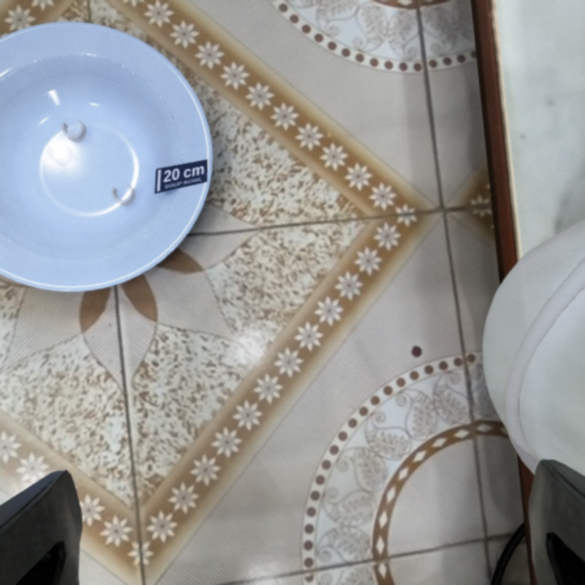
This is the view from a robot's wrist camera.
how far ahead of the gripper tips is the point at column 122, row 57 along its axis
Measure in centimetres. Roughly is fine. 35 cm.
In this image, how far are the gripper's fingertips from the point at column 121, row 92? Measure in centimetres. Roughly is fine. 39 cm.
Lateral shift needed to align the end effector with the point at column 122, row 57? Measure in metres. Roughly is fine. Left 0.13 m.
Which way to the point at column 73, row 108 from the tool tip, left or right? Left.
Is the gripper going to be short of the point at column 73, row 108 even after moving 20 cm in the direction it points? Yes.
